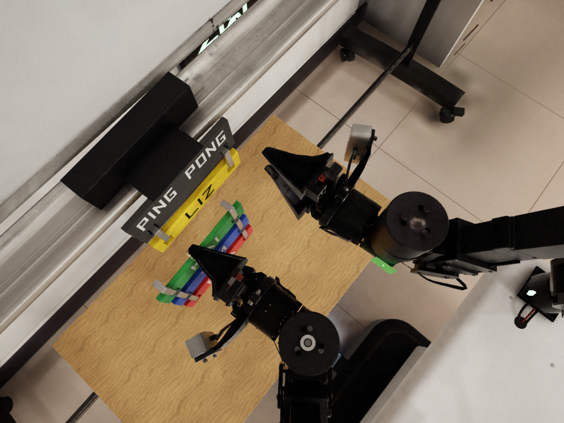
the green slat at 180,282 distance from lens	465 mm
the black ping pong sign at 175,174 or the surface at 173,356 farther away	the surface at 173,356
the yellow slat at 193,208 → the green slat at 180,282 length	98 mm
nearest pick (the surface at 276,224, the yellow slat at 193,208)	the yellow slat at 193,208
farther of the surface at 327,168 and the surface at 405,299	the surface at 405,299
Euclidean distance the black ping pong sign at 175,174 to the surface at 315,286	408 mm
the surface at 315,286 observed depth	696 mm
the surface at 546,284 camera distance	522 mm
